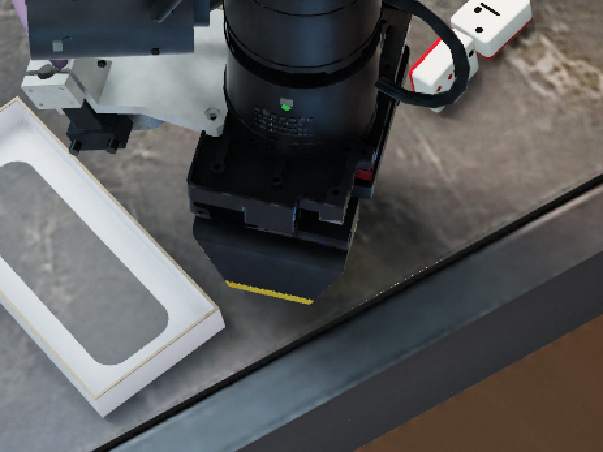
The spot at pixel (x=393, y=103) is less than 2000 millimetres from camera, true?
Yep.

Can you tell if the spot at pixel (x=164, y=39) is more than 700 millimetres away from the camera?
Yep.

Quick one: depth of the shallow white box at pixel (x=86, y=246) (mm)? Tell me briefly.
About 1248 millimetres from the camera.

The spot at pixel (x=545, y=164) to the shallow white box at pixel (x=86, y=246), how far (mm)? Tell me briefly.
That's roughly 193 millimetres.

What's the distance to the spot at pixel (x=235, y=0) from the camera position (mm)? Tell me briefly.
Maybe 1058 millimetres.

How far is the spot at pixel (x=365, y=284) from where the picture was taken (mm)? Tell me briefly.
The depth is 1215 millimetres.

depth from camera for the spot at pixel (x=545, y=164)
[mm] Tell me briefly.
That's 1233 millimetres.

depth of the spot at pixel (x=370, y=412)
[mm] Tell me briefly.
Looks like 1207 millimetres.

